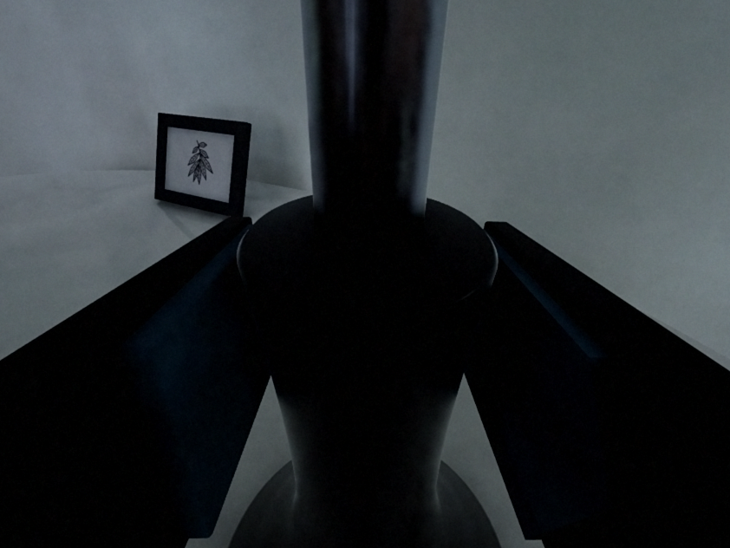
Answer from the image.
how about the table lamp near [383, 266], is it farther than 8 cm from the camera No
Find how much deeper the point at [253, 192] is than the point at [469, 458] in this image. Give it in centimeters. 35.1 cm
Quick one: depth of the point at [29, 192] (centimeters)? 55.9 cm
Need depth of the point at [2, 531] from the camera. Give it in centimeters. 2.2 cm
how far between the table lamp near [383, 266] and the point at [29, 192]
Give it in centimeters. 74.1 cm
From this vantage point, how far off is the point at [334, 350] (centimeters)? 3.7 cm
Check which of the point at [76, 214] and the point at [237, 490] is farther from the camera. The point at [76, 214]
